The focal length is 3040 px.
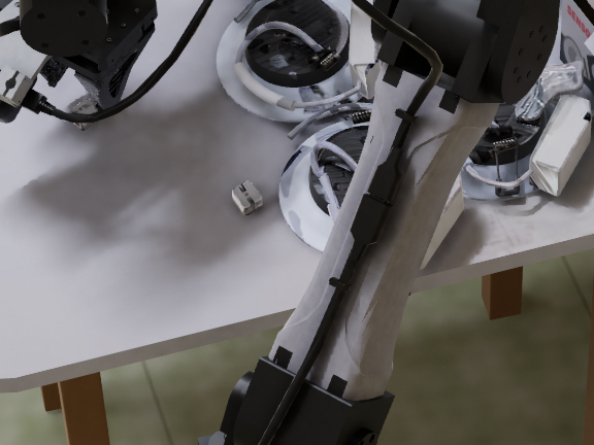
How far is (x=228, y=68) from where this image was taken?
2192 mm

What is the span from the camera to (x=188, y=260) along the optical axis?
2085 mm

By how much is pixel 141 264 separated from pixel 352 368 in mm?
329

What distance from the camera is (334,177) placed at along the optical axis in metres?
2.090

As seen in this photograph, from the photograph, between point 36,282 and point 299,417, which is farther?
point 36,282

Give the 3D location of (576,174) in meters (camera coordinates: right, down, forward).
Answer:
(0.195, -0.033, 2.123)

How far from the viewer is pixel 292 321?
5.937ft

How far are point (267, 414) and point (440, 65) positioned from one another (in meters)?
0.250

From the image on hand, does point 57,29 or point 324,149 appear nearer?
point 57,29

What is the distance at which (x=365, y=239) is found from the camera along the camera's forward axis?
1.770m

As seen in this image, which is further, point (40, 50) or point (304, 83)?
point (304, 83)

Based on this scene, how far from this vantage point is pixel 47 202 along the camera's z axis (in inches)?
83.60

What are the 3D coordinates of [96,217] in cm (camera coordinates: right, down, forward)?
(-13.9, -0.3, 211.3)

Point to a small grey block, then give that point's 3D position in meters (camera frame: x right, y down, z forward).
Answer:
(254, 200), at (-0.030, -0.015, 2.106)

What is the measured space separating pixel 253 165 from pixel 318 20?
0.123 meters

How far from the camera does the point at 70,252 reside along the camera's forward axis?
6.867 feet

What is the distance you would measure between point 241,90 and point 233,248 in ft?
0.471

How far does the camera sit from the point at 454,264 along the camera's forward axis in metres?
2.075
